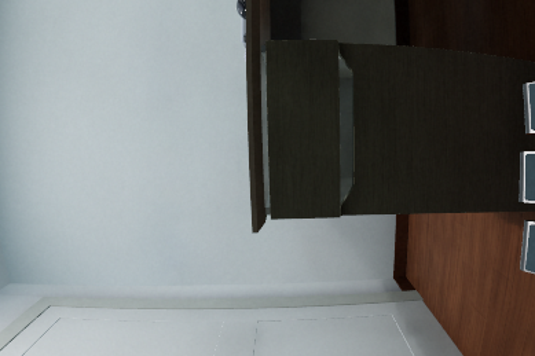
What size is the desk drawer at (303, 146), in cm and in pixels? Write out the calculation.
Actual size ≈ 33.1 cm
Edge pixels: (302, 40), (304, 218)
Apparent size = √((304 − 302)² + (218 − 40)²) = 178 px
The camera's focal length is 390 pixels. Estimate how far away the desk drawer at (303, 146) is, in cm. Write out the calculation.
Depth = focal length × actual size ÷ apparent size = 390 × 33.1 ÷ 178 = 72.5 cm
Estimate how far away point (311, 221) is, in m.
2.125
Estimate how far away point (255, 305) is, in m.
1.896
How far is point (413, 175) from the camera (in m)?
0.746
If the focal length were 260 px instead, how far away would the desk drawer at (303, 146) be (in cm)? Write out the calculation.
Depth = focal length × actual size ÷ apparent size = 260 × 33.1 ÷ 178 = 48.3 cm
